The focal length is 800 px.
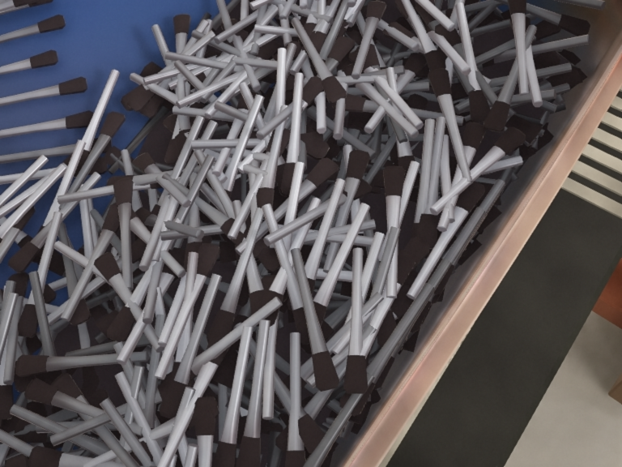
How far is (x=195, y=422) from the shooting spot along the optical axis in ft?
0.699

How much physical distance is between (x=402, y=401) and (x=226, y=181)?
0.357ft

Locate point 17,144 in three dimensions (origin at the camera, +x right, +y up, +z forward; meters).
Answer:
(-0.105, 0.032, 0.287)

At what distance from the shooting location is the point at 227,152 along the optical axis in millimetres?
250

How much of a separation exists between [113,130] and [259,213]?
0.251 feet

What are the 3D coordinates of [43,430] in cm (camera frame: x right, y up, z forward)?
(-7.6, -5.5, 22.7)

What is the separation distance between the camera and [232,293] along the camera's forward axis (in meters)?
0.225

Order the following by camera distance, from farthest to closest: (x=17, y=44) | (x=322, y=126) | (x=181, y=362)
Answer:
(x=17, y=44)
(x=322, y=126)
(x=181, y=362)

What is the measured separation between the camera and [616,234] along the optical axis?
0.273 meters

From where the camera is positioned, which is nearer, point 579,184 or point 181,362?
point 181,362

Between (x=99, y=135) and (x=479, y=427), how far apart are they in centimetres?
16.3

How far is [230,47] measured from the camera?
0.280m

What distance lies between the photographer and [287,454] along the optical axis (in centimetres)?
20.9

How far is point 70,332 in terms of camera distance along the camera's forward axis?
25.2cm

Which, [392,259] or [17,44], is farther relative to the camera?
[17,44]

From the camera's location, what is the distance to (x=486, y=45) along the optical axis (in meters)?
0.271

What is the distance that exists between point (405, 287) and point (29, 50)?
0.177m

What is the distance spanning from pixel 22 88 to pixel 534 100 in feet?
0.604

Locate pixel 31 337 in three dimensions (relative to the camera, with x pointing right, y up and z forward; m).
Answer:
(-0.085, -0.032, 0.245)

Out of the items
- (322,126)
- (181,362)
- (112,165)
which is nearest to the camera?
(181,362)

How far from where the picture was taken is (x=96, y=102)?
29.2 centimetres

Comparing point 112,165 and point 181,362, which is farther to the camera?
point 112,165

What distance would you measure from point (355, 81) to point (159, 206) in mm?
74
